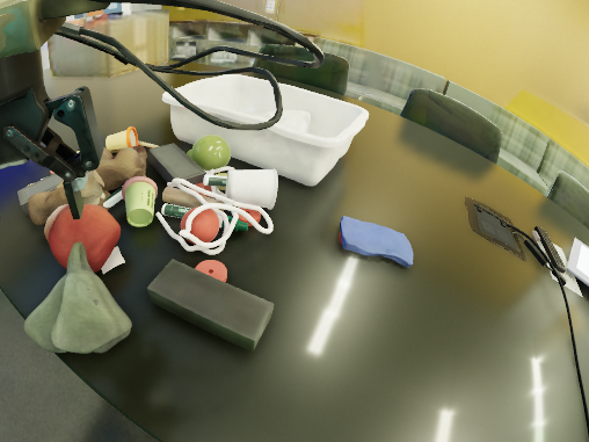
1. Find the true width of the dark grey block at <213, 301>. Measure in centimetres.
5.2cm
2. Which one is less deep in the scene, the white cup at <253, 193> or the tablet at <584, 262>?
The white cup
